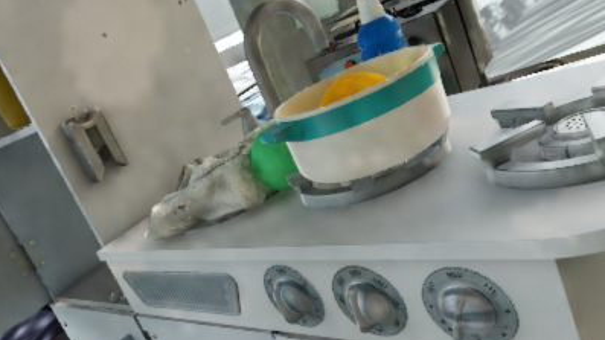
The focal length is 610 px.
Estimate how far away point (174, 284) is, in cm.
61.9
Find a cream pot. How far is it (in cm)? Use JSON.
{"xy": [363, 133], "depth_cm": 41.4}
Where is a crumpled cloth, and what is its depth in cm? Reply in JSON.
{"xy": [227, 180], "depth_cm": 57.8}
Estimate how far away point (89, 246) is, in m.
0.966
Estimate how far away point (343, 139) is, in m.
0.420
